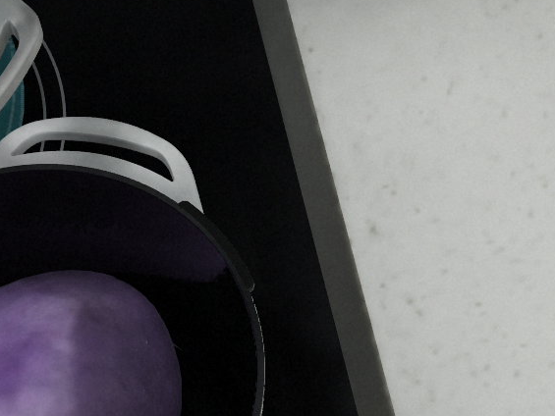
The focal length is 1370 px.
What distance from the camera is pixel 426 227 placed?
1.436 feet

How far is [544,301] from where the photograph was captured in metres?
0.42

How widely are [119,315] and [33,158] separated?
47mm

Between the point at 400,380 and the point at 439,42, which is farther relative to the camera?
the point at 439,42

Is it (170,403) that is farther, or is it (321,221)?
(321,221)

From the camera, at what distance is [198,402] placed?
0.41 m

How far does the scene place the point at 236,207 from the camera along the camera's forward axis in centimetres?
43.7

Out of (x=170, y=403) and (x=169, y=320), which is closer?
(x=170, y=403)

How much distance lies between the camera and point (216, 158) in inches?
17.53

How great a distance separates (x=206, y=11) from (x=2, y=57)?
0.09 meters

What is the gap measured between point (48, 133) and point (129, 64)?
0.10 m

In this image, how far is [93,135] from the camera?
36.3 cm

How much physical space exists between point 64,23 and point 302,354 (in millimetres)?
146

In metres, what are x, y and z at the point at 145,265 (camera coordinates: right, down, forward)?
(-0.037, 0.016, 0.387)

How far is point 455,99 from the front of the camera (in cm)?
45.9

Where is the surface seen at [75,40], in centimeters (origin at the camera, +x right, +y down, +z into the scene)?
(-6.9, -5.7, 46.8)

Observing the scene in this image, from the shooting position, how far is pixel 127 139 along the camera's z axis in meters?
0.36
